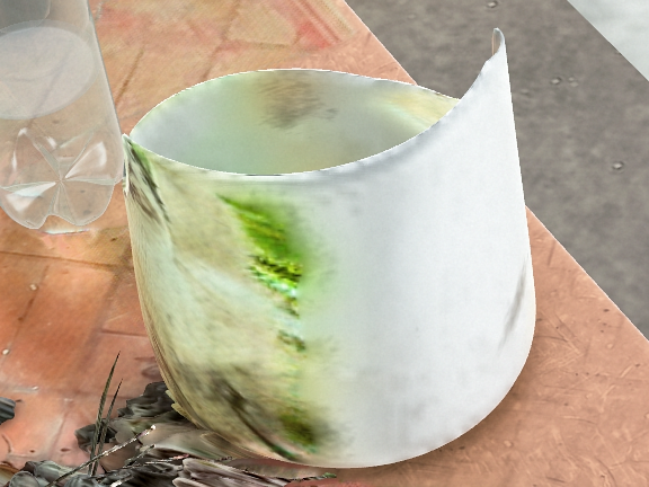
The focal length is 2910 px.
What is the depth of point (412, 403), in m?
1.511
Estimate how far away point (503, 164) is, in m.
1.467
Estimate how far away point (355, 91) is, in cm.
160.8
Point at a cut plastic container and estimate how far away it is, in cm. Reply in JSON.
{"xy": [296, 211], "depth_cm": 140.6}
